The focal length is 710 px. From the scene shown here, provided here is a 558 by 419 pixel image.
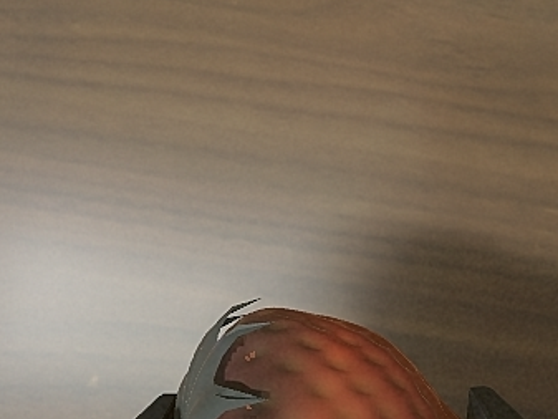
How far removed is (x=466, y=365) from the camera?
195mm

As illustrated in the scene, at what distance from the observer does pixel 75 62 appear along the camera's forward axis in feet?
0.672

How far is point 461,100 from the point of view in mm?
198

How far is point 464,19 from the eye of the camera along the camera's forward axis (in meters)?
0.198

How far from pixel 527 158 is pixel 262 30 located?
0.084 metres

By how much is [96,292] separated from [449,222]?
100mm

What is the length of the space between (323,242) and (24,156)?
88 millimetres

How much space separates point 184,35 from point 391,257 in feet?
0.283

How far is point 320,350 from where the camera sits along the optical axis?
87 mm

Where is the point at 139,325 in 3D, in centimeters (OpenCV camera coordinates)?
(-3.8, 3.2, 20.1)

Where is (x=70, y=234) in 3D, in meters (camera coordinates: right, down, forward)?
(-0.058, 0.007, 0.203)

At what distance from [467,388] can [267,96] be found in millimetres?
99

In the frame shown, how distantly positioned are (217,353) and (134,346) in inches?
4.71

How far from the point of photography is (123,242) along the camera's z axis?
20.2 centimetres

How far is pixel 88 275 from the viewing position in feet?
0.663

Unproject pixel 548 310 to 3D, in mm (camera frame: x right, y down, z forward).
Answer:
(75, 28, 194)

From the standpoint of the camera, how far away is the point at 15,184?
204mm

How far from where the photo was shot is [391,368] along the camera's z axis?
88mm
